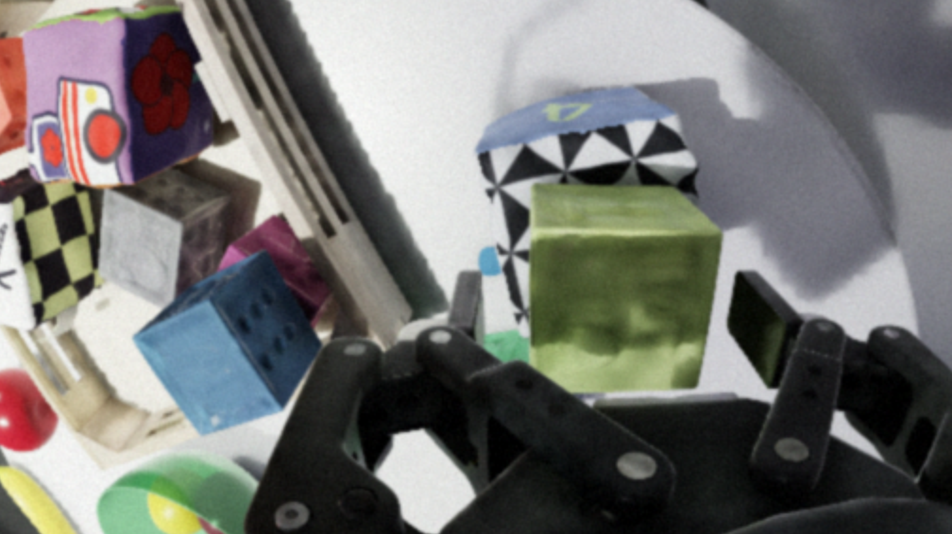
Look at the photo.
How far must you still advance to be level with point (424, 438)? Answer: About 113 mm
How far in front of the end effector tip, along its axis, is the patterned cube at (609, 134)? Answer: About 32 mm
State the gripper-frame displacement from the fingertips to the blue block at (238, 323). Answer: Left by 140 mm; down by 22 mm; forward by 16 mm
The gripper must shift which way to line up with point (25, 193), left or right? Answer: Left
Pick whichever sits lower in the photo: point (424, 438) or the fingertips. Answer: Point (424, 438)
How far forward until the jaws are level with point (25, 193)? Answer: About 59 mm
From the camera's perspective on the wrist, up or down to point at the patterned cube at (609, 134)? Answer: Up
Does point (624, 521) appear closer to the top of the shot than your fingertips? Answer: No
